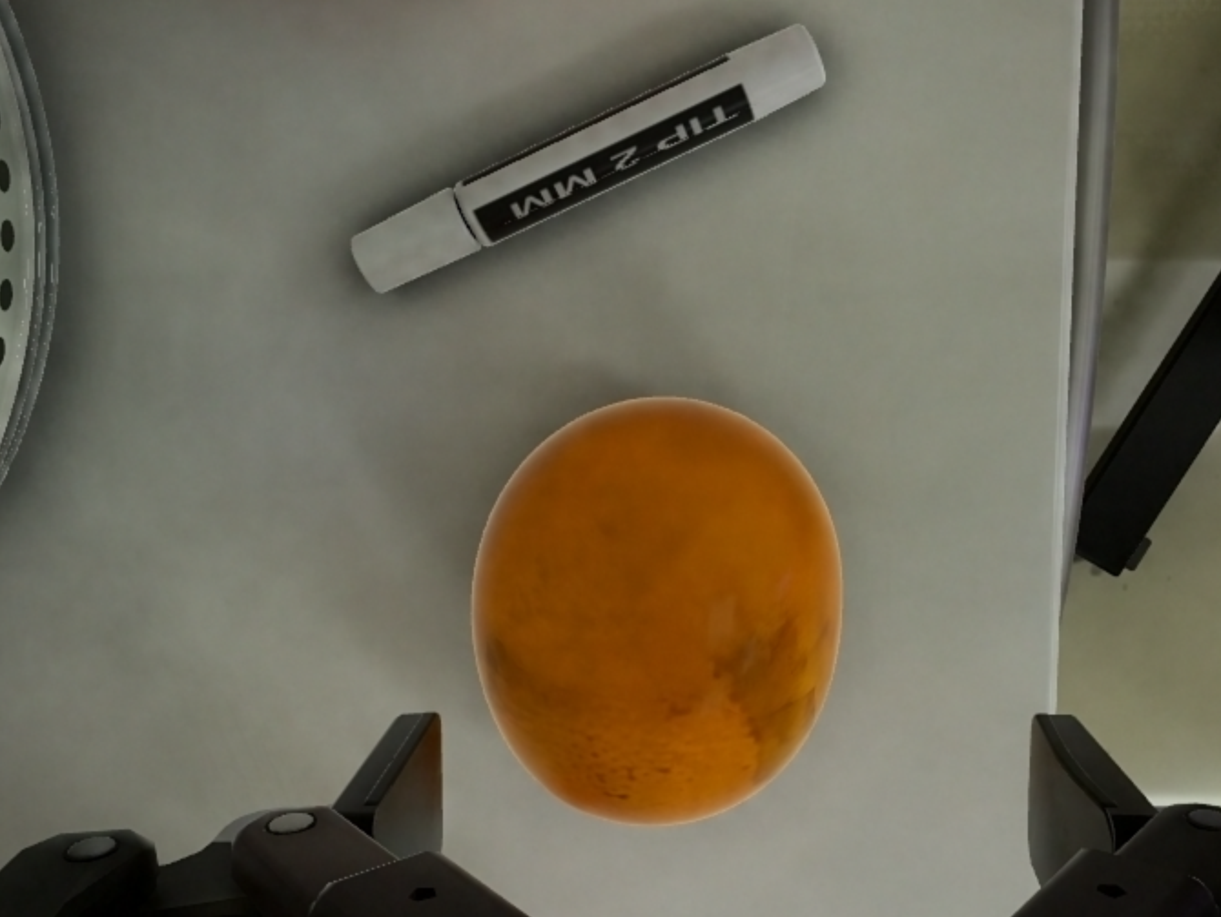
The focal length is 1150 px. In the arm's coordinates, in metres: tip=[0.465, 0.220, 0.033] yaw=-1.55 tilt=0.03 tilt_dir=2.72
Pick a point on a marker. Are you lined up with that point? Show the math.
Marker: at (755, 86)
Going straight down, the gripper lands at: (727, 679)
Offset right in the picture ≈ 0.006 m
Offset up in the picture ≈ 0.120 m
Picture right, in the arm's axes = (cos(yaw), sin(yaw)) = (cos(-1.55), sin(-1.55)) = (0.021, -1.000)
Picture up, in the arm's axes = (-sin(yaw), cos(yaw)) = (1.000, 0.021)
Move = offset right * picture right + offset up * picture up = 0.006 * (0.021, -1.000) + 0.120 * (1.000, 0.021) = (0.120, -0.003) m
New position = tip + move = (0.465, 0.220) + (0.120, -0.003) = (0.585, 0.217) m
Distance to move = sqrt(0.120^2 + (-0.003)^2) = 0.120 m
Lined up (within 0.02 m)? 0.120 >= 0.02, so no
